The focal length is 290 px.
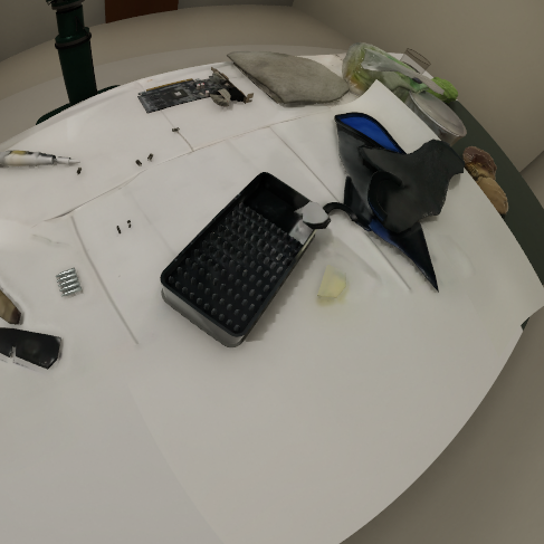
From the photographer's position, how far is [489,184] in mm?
479

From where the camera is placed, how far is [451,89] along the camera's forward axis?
62.1 centimetres

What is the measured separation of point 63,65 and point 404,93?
113.2 centimetres

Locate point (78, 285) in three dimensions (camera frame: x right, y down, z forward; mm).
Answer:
(-195, 17, 246)

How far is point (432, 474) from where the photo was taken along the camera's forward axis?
0.426 m

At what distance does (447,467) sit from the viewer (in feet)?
1.353

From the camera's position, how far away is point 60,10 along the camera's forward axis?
0.463 metres

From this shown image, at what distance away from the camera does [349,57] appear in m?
0.481

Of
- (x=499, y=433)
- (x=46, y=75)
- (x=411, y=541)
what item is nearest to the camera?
(x=411, y=541)

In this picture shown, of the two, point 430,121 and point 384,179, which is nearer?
point 384,179

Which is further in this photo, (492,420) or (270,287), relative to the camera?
(492,420)

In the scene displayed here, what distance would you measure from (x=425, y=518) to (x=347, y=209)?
0.554 m

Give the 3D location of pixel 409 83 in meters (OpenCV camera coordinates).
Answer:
(0.300, -0.402, 0.477)

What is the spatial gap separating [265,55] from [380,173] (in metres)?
0.372

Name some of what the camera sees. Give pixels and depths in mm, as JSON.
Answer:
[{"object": "graphics card board", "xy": [156, 99], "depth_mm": 372}, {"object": "grey towel", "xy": [282, 85], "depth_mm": 432}, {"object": "black rectangular case", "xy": [204, 273], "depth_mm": 254}]

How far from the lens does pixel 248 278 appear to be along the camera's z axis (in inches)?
10.35

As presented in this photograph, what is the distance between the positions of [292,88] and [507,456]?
76.6cm

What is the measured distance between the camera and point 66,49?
59.7 cm
